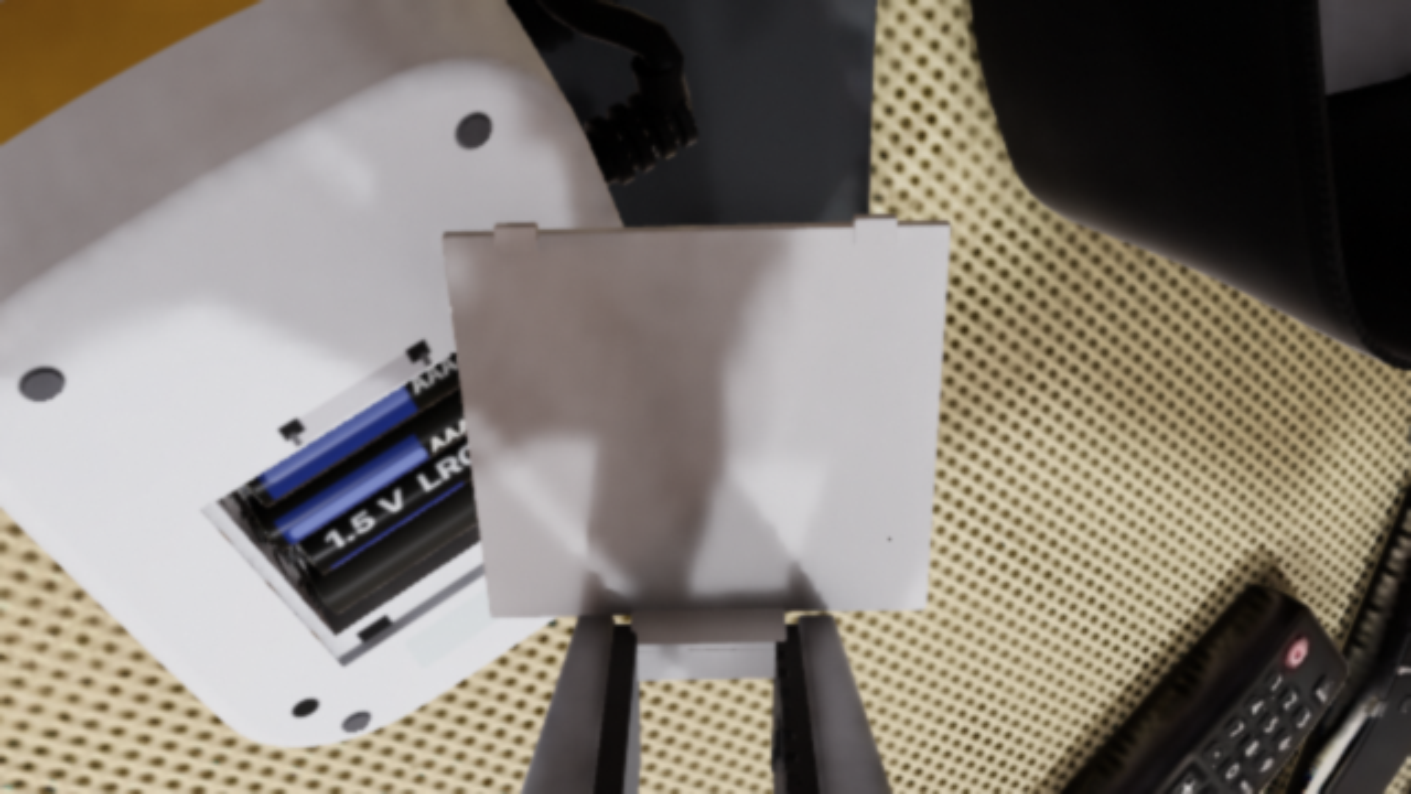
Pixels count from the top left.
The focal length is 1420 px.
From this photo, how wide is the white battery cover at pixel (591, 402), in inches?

2.1 inches.

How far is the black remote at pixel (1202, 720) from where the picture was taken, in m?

0.393 metres.

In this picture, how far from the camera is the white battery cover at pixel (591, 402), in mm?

161 millimetres.

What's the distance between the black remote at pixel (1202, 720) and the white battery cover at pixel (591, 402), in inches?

11.5 inches.

